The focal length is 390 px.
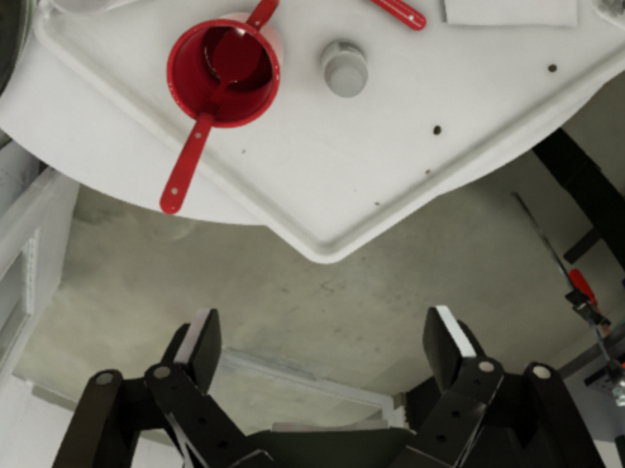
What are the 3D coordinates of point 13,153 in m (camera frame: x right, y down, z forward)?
(-0.977, -0.272, 1.000)

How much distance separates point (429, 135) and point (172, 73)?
0.258m

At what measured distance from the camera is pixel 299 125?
1.273 ft

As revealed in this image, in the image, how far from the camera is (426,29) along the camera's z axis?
31.7 cm

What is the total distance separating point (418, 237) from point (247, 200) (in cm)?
110.2

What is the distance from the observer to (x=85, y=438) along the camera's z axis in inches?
3.11

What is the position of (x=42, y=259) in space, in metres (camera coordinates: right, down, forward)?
(-0.990, 0.088, 1.194)

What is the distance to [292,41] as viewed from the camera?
0.332 metres

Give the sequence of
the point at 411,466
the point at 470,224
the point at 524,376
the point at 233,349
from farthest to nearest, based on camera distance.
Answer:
the point at 233,349, the point at 470,224, the point at 524,376, the point at 411,466

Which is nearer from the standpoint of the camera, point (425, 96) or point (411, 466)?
point (411, 466)

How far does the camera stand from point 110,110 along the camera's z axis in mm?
381

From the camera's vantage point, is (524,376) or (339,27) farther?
(339,27)

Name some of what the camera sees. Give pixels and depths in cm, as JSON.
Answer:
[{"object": "red-handled spoon", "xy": [242, 44], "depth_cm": 32.4}, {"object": "small shaker", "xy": [353, 61], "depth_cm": 28.7}, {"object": "knife", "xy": [397, 5], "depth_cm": 29.6}]

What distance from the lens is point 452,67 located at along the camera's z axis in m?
0.339

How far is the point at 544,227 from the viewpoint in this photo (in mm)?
1360

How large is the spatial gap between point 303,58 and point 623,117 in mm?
1323

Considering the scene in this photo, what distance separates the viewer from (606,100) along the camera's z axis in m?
1.005

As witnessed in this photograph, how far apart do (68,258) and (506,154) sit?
5.891ft
